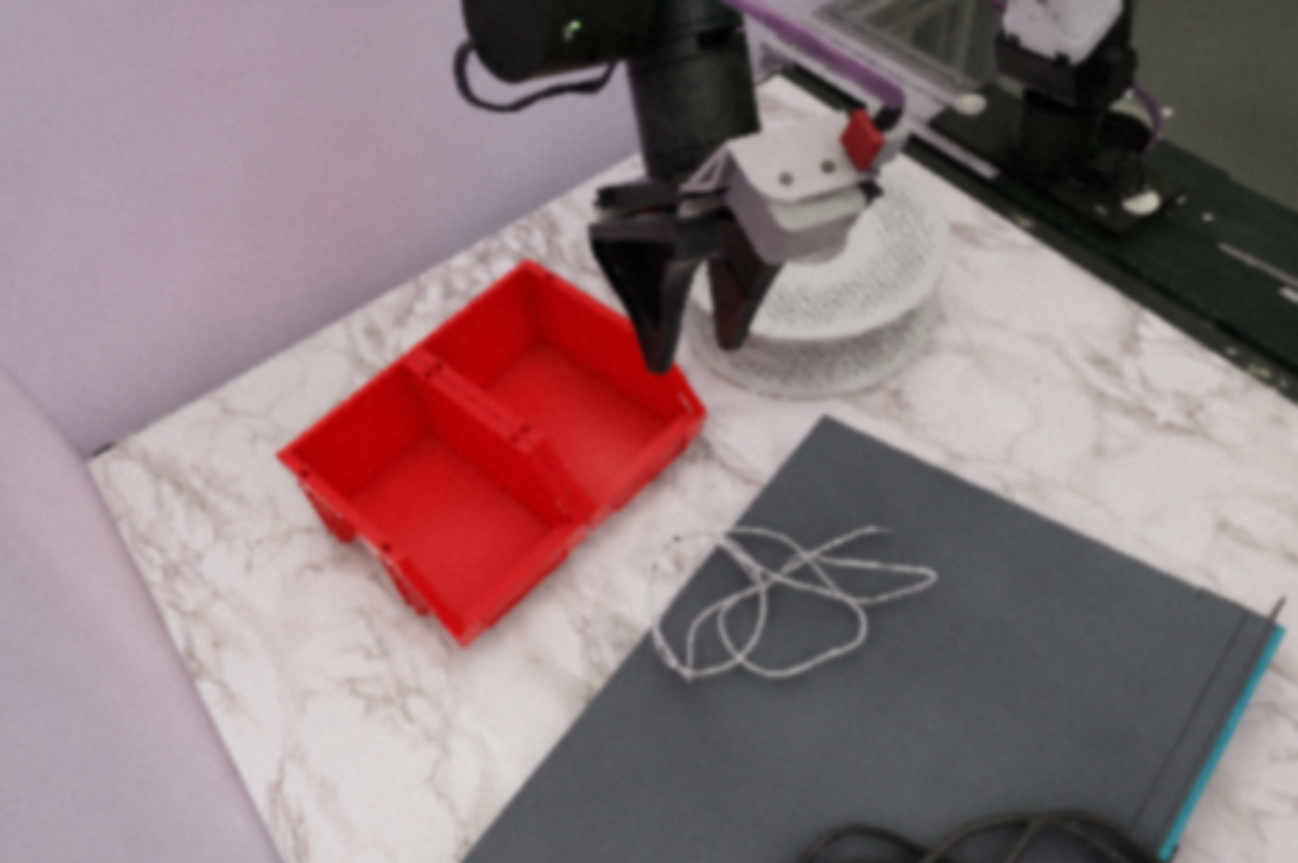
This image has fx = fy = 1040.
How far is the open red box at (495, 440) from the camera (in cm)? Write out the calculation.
Actual size ≈ 18.9 cm
Endpoints: (410, 348), (584, 537)
Size in pixels = √((584 - 410)² + (537 - 348)²) = 257 px
Distance = focal length · actual size / size in pixels = 1040 · 18.9 / 257 = 76.5 cm
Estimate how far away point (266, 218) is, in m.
0.83
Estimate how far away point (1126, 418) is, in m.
0.72
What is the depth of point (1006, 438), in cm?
72.3
